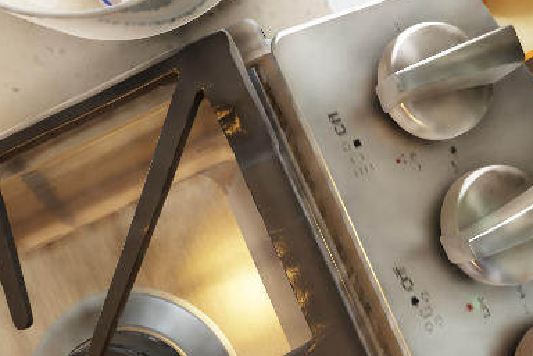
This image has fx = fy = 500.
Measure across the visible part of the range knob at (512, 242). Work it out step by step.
True span ≈ 4.9 cm
Edges: (505, 285), (526, 173)
Apparent span = √((526 − 505)² + (285 − 173)²) = 114 px
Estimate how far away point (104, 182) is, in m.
0.27
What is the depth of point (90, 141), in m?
0.26
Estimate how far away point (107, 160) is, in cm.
26.6
